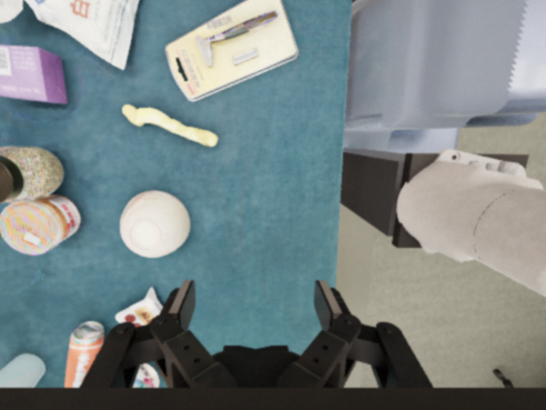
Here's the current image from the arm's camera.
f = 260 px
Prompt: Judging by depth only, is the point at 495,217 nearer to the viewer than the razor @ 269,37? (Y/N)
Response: Y

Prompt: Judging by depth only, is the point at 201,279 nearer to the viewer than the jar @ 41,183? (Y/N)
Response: N

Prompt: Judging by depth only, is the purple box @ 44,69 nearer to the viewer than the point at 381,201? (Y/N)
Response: Y

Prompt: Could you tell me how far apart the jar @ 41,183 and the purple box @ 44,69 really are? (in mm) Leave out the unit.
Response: 159

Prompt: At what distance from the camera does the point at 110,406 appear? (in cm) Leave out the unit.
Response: 3.0

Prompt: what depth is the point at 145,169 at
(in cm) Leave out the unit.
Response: 42.1

